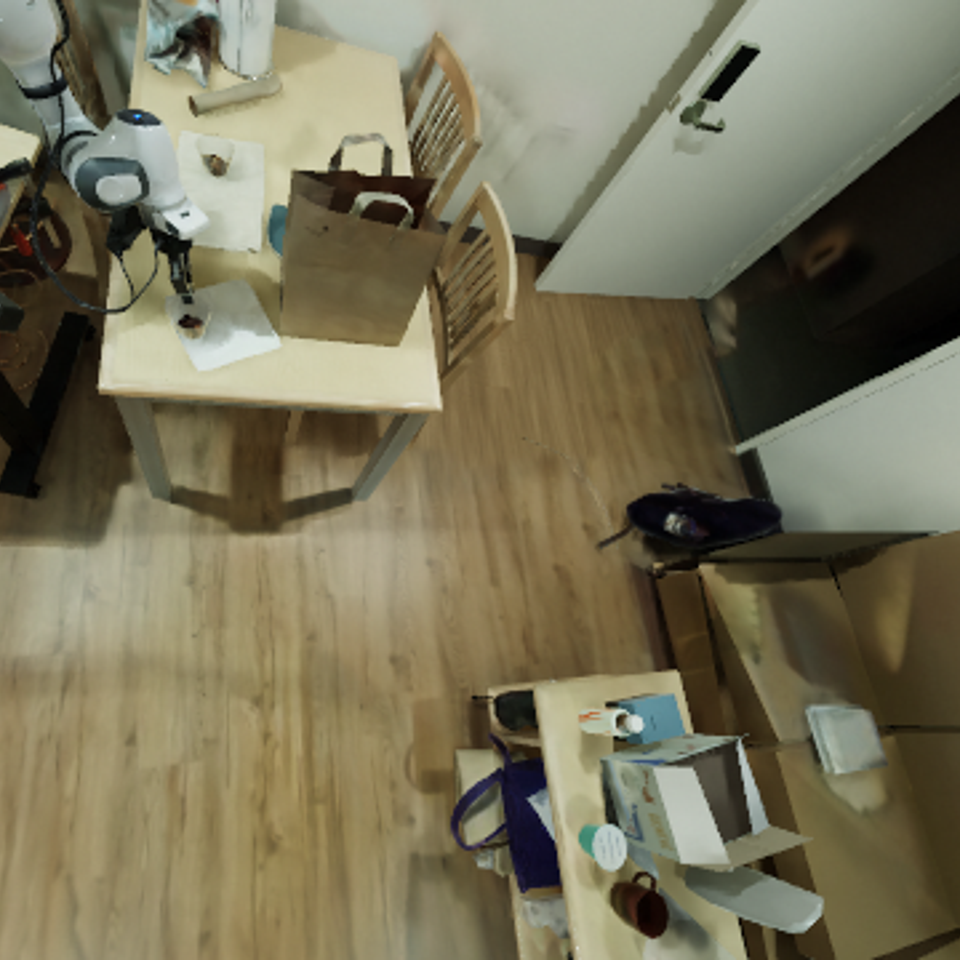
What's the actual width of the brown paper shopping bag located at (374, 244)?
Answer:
approx. 1.0 feet
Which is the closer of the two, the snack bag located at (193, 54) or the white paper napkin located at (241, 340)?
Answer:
the white paper napkin
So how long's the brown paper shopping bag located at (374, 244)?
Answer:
approx. 1.5 feet
